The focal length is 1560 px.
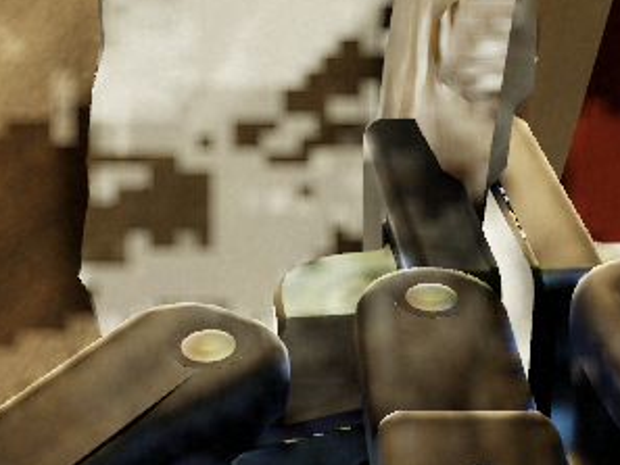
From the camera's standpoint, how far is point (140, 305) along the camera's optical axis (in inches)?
8.50

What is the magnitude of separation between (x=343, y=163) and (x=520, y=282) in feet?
0.21

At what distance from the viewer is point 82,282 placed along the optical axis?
211 millimetres

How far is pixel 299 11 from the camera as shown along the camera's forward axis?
0.18 metres

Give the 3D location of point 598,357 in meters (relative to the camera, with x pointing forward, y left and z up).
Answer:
(0.121, -0.022, -0.009)

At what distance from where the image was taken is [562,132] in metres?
0.38

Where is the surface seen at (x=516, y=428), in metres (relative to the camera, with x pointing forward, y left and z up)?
(0.102, -0.013, -0.013)

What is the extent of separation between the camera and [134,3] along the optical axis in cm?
17.6

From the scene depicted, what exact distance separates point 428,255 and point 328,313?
0.01 meters

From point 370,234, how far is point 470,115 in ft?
0.08

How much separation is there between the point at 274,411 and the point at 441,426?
1.9cm

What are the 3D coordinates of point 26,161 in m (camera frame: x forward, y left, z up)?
(0.191, 0.035, 0.009)

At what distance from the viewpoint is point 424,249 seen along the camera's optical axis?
0.14 m

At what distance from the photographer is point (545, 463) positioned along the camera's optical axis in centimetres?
9.8

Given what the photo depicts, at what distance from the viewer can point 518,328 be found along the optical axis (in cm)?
14.1

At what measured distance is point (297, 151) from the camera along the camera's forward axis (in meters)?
0.20
